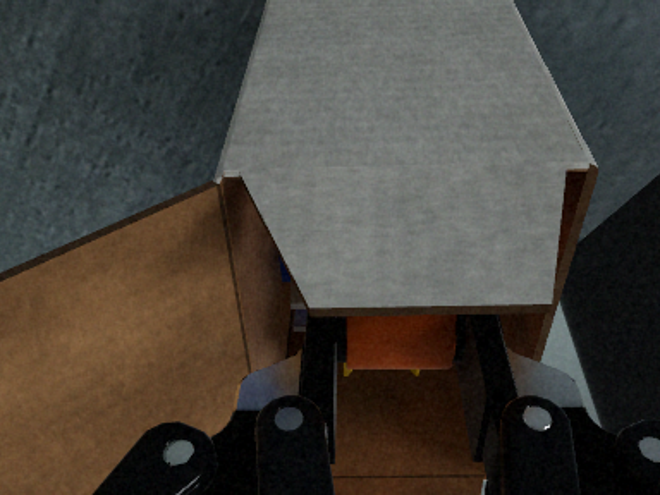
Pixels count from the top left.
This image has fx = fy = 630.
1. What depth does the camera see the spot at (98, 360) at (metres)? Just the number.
0.142
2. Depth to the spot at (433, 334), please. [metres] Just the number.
0.137
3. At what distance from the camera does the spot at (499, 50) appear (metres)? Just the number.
0.181
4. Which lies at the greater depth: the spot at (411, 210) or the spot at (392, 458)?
spot at (392, 458)
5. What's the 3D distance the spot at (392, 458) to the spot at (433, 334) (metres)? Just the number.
0.111
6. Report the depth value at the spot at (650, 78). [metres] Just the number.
0.276
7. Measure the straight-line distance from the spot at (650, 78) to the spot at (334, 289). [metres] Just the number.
0.230
